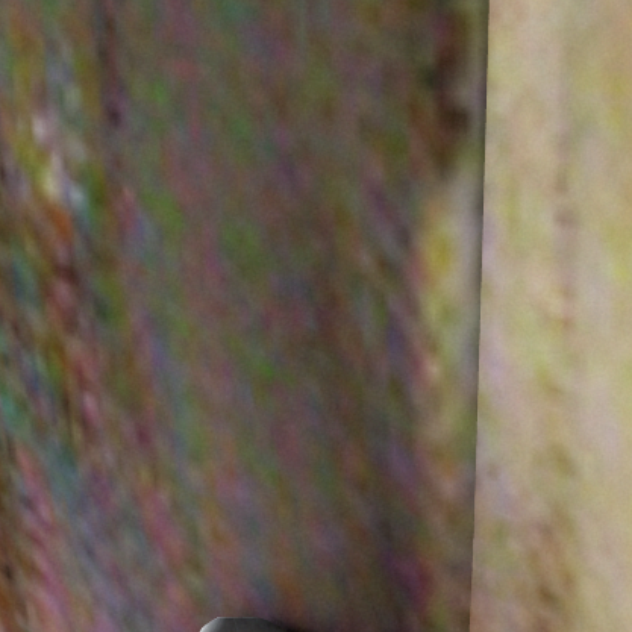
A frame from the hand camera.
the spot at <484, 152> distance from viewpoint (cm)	8.3
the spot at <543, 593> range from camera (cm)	8.5
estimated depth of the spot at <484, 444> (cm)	8.6
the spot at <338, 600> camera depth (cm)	9.6
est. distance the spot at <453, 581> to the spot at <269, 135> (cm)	2.7
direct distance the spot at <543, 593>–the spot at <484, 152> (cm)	2.3
